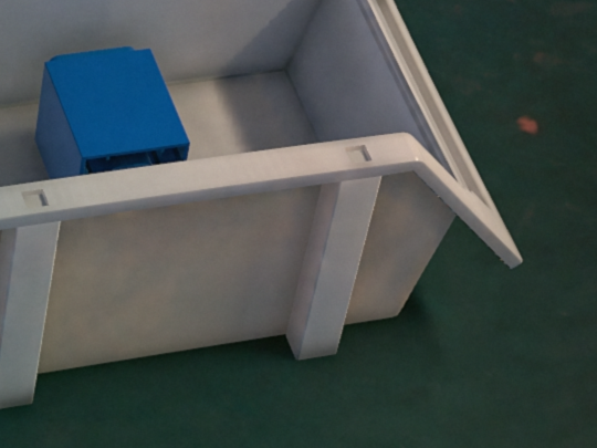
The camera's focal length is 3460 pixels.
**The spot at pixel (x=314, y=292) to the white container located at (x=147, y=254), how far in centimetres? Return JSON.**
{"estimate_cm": 5.0}

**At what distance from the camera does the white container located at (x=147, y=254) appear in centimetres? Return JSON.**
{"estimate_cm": 92.5}

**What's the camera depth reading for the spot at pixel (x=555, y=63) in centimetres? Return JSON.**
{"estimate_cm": 106.5}

